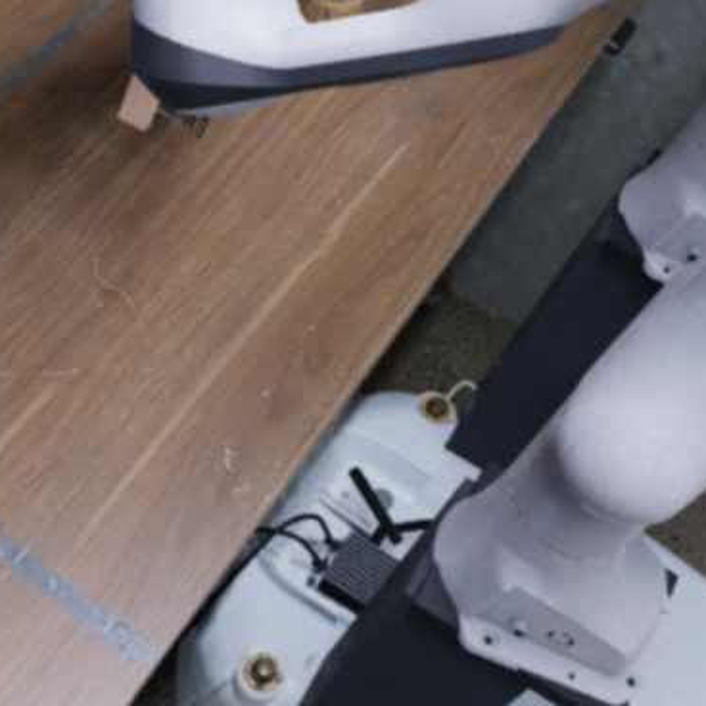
camera depth of the point at x=670, y=685 ... 176 cm
the point at x=396, y=536 vs the point at x=119, y=158 nearer camera ... the point at x=119, y=158
closest between the point at x=515, y=424 and the point at x=206, y=568 ... the point at x=206, y=568
the point at x=127, y=357 z-depth ... 121 cm
Euclidean the point at x=515, y=424–the point at x=206, y=568 ... 72 cm
